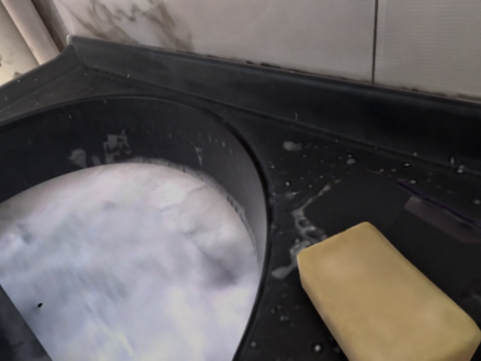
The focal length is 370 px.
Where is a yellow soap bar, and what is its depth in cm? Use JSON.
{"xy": [340, 271], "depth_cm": 17.5}
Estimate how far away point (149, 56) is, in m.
0.438
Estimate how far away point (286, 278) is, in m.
0.214
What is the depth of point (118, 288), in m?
0.350
